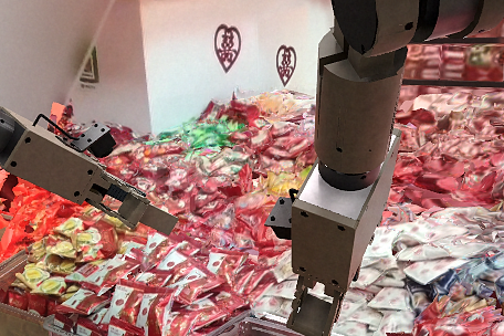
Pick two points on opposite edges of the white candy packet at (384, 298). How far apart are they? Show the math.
Real size ≈ 4.1 cm
Opposite edges: (373, 298), (404, 298)
Size in the image = 404 − 373 = 31 px
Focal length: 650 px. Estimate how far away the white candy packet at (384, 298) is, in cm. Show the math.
Depth = focal length × real size ÷ size in the image = 650 × 4.1 ÷ 31 = 86.0 cm
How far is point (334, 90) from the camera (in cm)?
32.1
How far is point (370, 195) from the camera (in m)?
0.38
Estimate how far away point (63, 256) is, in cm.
94.4
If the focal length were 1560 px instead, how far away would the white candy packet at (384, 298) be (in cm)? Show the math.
Depth = focal length × real size ÷ size in the image = 1560 × 4.1 ÷ 31 = 206.3 cm
